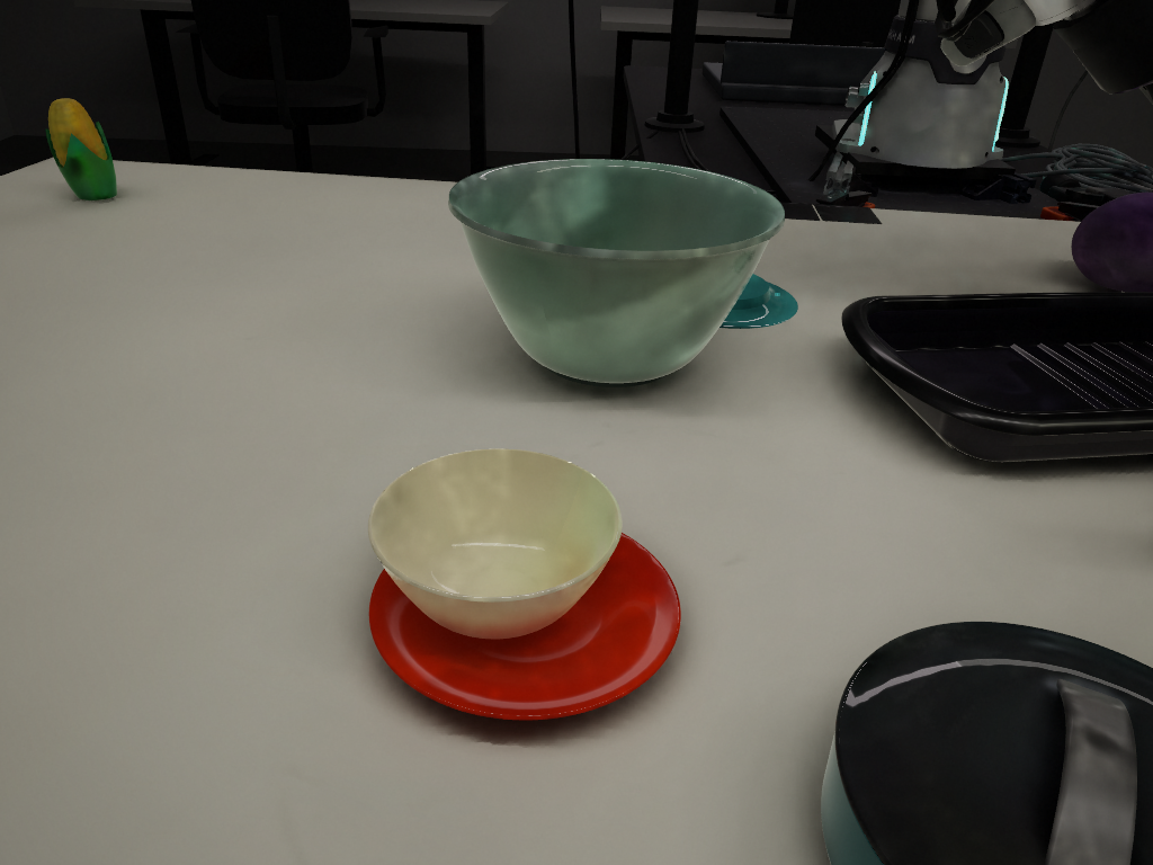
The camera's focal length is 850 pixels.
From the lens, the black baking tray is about 17.5 inches away.
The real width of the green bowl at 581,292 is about 5.1 inches.
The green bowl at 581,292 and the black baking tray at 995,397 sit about 9.1 inches from each other.
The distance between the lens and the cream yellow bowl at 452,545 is 11.9 inches.
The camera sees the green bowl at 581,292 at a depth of 14.8 inches.
